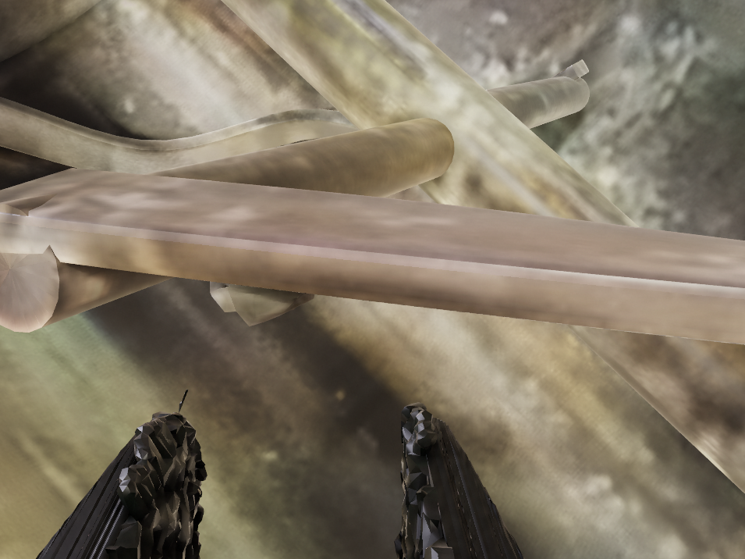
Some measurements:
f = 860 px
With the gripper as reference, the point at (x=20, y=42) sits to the left.
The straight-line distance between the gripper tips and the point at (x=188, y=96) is 37.7cm.
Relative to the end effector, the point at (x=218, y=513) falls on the left.
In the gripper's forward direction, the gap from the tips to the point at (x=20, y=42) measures 35.2cm.
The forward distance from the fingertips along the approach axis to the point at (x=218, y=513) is 13.7cm.
